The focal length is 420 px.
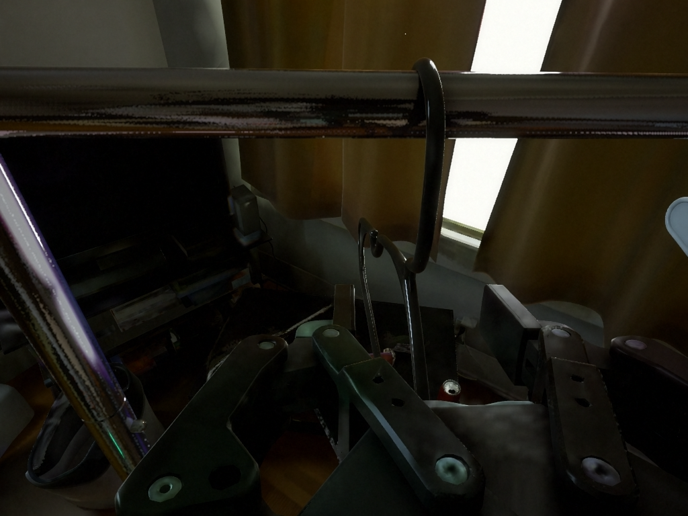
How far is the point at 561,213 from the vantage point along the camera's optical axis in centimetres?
113.6

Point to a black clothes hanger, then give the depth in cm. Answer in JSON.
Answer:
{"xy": [412, 304], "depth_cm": 19.5}

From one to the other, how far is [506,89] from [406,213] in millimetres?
1440

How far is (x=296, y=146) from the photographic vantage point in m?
1.538

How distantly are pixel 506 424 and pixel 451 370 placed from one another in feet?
4.916

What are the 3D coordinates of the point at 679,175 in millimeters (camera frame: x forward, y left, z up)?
(1012, -816, 202)

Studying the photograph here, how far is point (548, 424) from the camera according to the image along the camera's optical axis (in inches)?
3.60

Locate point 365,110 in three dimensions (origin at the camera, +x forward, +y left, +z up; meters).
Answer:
(0.144, -0.007, 0.051)

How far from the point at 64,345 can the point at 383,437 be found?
7.88 inches

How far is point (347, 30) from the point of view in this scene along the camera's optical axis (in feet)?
4.166

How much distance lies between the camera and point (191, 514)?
6.8 centimetres

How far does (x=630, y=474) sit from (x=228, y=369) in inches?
3.36

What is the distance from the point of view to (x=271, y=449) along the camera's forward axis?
170.2 centimetres

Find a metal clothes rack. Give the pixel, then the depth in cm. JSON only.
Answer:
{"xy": [119, 102], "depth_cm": 13.8}

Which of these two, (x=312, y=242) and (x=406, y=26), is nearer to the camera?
(x=406, y=26)

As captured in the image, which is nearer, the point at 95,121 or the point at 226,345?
the point at 95,121

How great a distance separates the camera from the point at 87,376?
0.231 meters

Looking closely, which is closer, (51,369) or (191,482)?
(191,482)

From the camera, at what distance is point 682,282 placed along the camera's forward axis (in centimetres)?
111.4
